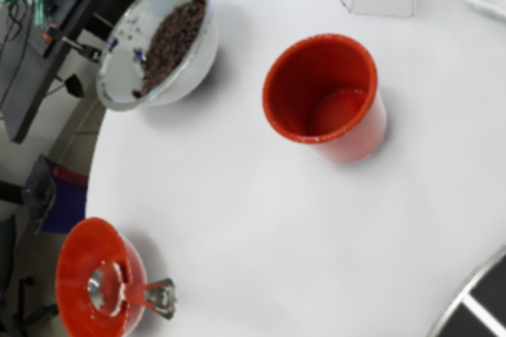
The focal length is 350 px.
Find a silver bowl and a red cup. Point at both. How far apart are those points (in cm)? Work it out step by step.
Silver bowl: at (118, 70), depth ≈ 45.3 cm
Red cup: at (311, 88), depth ≈ 31.2 cm
Gap across the image ≈ 24.6 cm
Depth gap = 45.3 − 31.2 = 14.1 cm
Straight-line distance = √(gap across the image² + depth gap²) = √(24.6² + 14.1²) = 28.4 cm
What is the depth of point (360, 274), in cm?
26.7
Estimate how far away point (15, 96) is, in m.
0.566
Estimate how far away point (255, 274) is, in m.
0.318
